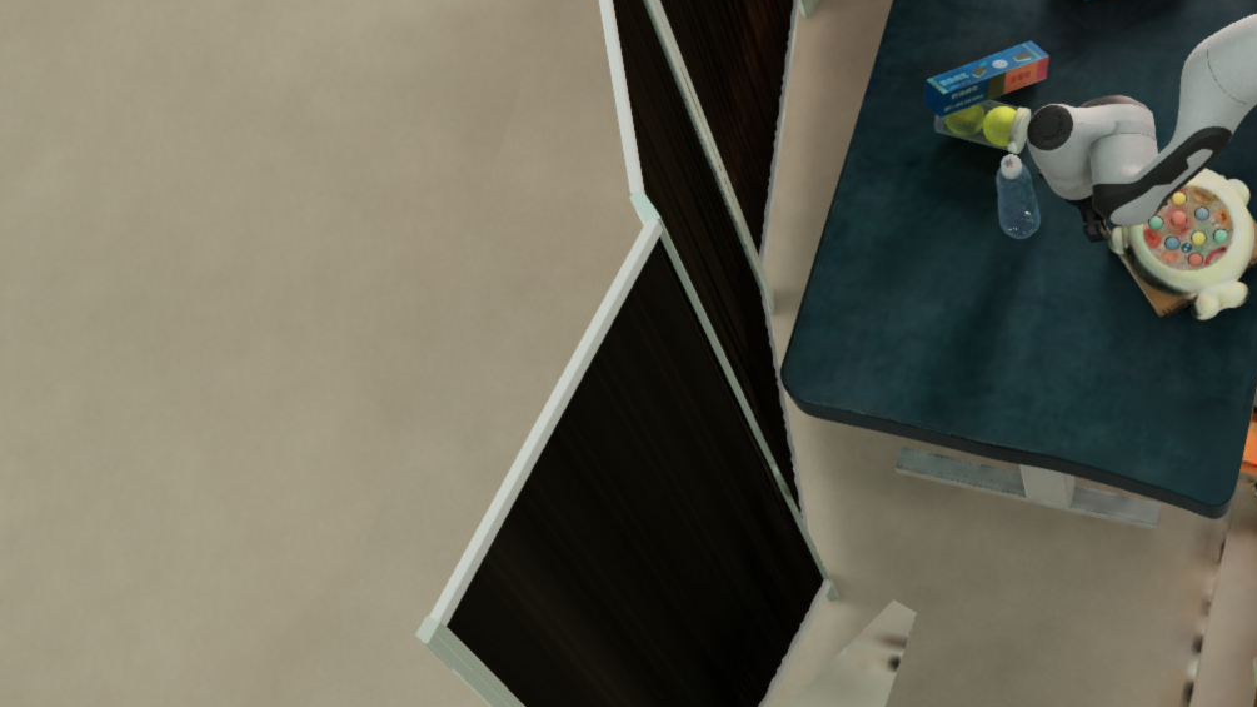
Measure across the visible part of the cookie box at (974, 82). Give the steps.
Real span ≈ 22.4 cm
Edges: (923, 102), (1049, 55)
Apparent span = sqrt((1049 - 923)^2 + (102 - 55)^2) = 134 px
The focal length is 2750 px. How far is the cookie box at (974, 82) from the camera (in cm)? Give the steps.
Depth = focal length * real span / apparent span = 2750 * 22.4 / 134 = 459.7 cm
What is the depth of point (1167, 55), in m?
4.428
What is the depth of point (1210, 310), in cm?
416.7
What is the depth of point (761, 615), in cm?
441.2
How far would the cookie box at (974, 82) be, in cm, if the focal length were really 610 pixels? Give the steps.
Depth = focal length * real span / apparent span = 610 * 22.4 / 134 = 102.0 cm
